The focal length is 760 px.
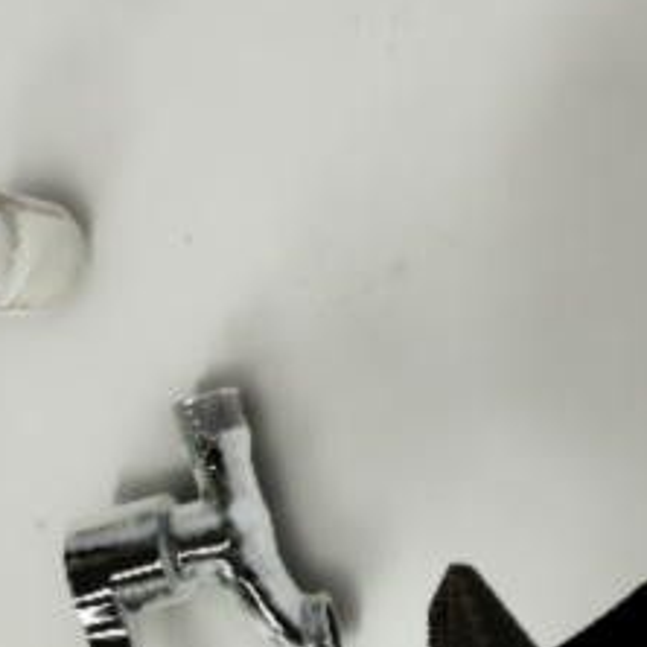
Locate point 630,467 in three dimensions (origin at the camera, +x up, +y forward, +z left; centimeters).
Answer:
(-3.2, 20.3, -6.9)

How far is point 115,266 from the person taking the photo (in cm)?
23.7

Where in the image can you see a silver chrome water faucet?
(129, 555)

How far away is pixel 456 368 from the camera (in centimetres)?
21.2

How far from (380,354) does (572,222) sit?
0.058 meters

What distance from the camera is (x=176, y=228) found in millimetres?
231

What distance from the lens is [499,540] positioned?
21.0 centimetres

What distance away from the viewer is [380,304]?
21.6cm

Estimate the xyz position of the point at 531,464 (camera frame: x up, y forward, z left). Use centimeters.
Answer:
(-3.3, 20.8, -4.9)

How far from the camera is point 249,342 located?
22.6cm

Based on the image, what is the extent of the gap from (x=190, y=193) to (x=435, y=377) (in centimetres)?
8.9

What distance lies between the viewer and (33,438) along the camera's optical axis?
0.807ft

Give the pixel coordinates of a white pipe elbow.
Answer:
(1,240)

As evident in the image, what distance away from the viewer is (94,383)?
0.786 feet
